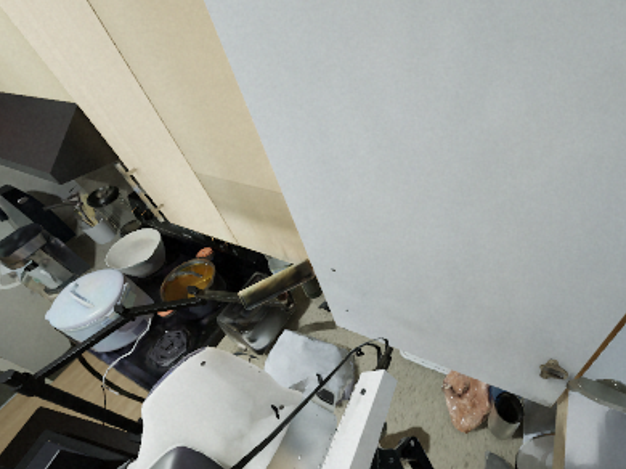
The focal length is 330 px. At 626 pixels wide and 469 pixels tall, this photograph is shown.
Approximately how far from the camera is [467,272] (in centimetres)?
37.5

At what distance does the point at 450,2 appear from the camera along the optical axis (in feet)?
0.641

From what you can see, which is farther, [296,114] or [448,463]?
[448,463]

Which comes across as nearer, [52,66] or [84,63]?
[84,63]

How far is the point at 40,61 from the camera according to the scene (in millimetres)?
816

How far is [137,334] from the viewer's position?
1529 millimetres

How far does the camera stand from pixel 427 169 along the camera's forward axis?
0.987 ft

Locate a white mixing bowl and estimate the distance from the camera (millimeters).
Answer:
(130,251), 1881 millimeters

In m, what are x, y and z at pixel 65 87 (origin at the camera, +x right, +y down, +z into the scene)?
(-0.525, -0.337, 0.841)

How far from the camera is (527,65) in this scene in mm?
193

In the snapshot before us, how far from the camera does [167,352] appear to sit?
1.472 meters

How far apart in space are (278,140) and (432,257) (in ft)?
0.764

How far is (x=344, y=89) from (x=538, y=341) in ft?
1.310

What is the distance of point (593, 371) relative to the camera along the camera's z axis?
0.388 m

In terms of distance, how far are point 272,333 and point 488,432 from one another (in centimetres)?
83.1

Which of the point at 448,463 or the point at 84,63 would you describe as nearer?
the point at 84,63

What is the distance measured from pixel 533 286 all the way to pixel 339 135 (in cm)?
27.1

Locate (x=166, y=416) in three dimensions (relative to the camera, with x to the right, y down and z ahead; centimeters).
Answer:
(-12.3, 16.4, 34.5)
